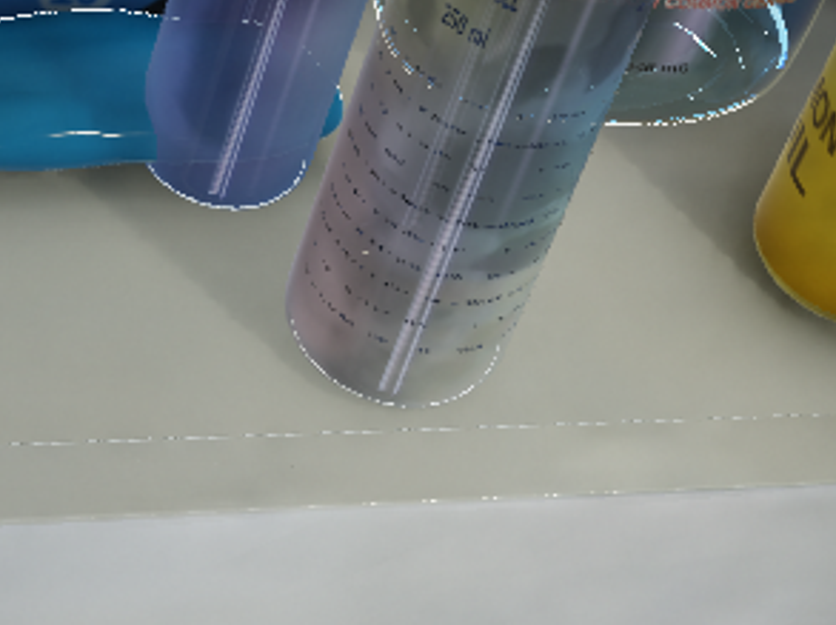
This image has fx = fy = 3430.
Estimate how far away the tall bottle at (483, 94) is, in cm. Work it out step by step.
Real size ≈ 4.6 cm
Edges: (368, 51), (598, 137)
Size in pixels = √((598 - 368)² + (137 - 51)²) = 246 px
Distance = focal length × real size / size in pixels = 3430 × 4.6 / 246 = 64.1 cm
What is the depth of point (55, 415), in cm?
66.5
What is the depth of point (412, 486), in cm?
68.3
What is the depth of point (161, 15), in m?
0.721
